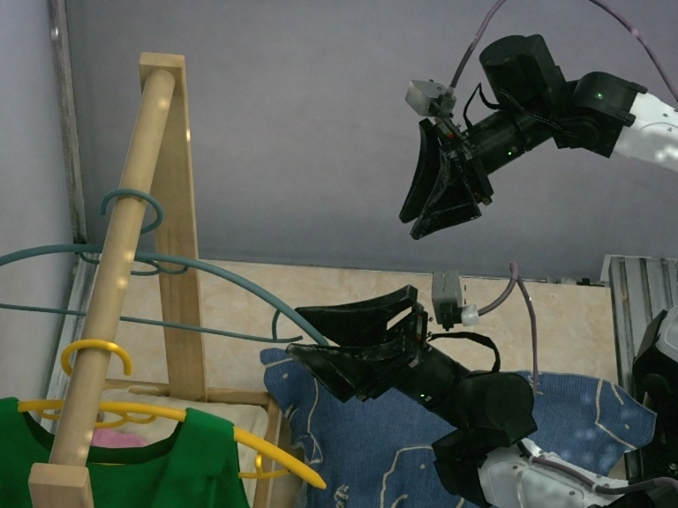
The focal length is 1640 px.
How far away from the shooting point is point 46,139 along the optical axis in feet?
6.854

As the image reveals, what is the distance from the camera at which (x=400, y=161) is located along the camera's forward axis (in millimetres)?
2207

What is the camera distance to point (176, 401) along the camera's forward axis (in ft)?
6.468

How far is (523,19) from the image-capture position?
203.3cm

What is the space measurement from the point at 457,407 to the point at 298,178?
2.285 ft

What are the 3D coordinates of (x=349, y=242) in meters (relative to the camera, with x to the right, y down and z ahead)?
(0.014, -0.017, 2.315)

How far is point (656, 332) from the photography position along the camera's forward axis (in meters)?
1.960

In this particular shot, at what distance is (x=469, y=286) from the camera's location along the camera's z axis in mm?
2250

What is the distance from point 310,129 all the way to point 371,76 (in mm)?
122

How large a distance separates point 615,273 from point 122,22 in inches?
29.98

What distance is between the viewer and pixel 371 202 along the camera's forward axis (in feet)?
7.417

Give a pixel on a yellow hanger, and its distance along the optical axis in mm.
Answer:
[317, 480], 1508 mm

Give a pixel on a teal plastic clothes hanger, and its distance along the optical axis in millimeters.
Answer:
[296, 317], 1609 millimeters

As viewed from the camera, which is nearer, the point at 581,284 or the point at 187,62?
the point at 187,62

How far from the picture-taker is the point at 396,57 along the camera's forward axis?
2.086 metres

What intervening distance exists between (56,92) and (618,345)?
0.817m

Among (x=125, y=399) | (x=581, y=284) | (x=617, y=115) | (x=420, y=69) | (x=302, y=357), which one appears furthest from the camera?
(x=581, y=284)

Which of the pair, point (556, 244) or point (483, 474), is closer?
point (483, 474)

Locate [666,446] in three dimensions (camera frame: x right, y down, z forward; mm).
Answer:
(400, 235, 1996)
